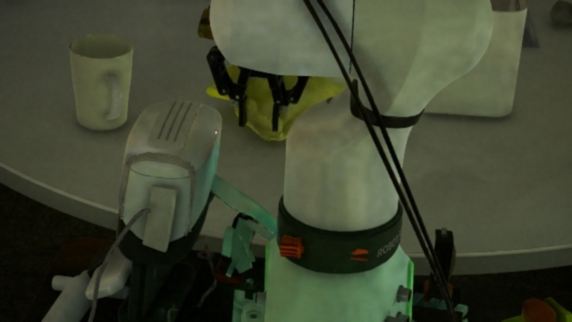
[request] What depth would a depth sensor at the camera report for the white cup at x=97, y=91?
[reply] approximately 2.25 m
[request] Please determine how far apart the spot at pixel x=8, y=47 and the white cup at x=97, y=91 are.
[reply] approximately 0.31 m
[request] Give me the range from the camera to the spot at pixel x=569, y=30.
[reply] approximately 2.65 m
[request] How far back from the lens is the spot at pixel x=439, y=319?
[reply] approximately 1.78 m
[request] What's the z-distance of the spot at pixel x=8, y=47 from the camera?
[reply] approximately 2.51 m
